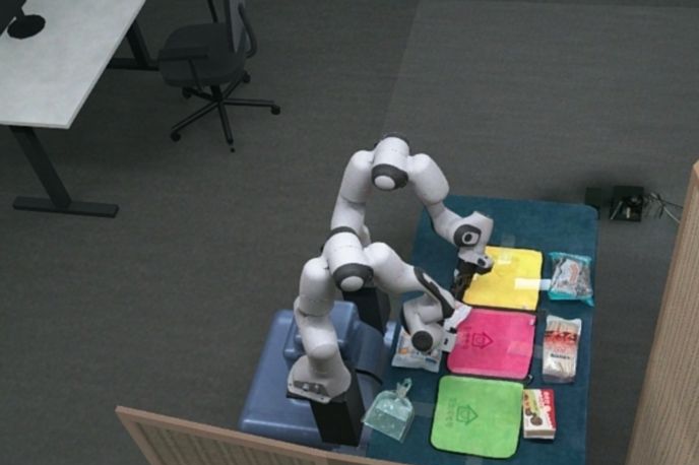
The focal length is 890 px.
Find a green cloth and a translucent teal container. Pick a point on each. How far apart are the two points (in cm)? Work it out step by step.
Green cloth: pixel (467, 404), depth ≈ 302.9 cm
Translucent teal container: pixel (395, 421), depth ≈ 298.2 cm
Gap in the image plane ≈ 25.0 cm
Depth gap = 302.9 - 298.2 = 4.7 cm
Total distance = √(gap in the image plane² + depth gap²) = √(25.0² + 4.7²) = 25.4 cm
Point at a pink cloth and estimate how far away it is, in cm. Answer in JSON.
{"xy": [482, 348], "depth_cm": 316.7}
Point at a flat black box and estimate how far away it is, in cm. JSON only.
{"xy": [629, 195], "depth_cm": 447.3}
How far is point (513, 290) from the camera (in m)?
3.31
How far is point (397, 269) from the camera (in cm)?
270.4
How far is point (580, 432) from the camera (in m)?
2.93
